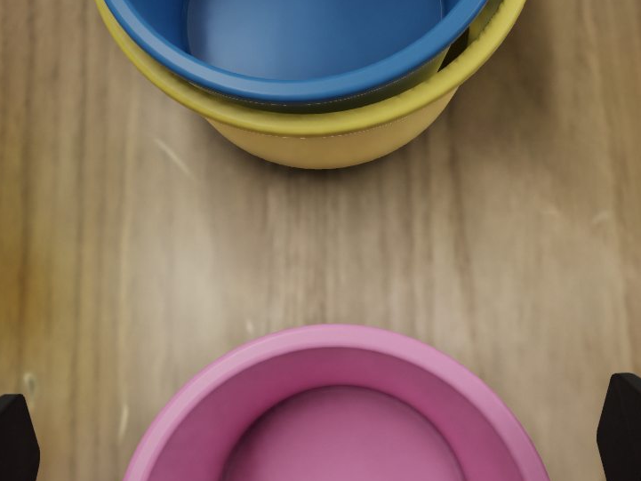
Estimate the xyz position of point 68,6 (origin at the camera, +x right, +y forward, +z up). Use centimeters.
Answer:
(-6.7, 19.7, 6.2)

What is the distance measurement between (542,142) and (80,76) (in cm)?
11.9

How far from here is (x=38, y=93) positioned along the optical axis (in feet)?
0.63

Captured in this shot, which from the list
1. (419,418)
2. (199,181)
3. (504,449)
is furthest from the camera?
(199,181)

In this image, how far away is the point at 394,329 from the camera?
0.569 feet

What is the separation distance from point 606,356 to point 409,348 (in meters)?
0.07

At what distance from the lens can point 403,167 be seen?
182 millimetres

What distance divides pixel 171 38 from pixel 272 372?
0.266ft

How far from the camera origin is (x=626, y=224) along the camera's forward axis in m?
0.18

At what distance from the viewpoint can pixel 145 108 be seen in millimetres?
189

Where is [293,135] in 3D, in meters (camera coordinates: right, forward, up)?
(-0.005, 0.138, 0.019)

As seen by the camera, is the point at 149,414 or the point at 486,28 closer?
the point at 486,28

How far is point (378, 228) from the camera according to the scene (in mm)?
179

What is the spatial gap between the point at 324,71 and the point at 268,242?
0.142 ft

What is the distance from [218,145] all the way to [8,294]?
6.3 cm

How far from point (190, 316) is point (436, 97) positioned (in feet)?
0.26

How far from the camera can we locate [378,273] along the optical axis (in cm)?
17.7

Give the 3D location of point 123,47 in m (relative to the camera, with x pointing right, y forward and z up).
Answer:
(-0.038, 0.142, 0.037)

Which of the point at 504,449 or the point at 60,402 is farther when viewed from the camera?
the point at 60,402

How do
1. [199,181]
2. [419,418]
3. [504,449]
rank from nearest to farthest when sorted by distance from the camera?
[504,449] < [419,418] < [199,181]

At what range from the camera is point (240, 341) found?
175mm

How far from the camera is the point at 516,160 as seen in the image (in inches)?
7.12

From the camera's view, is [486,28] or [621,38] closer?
[486,28]
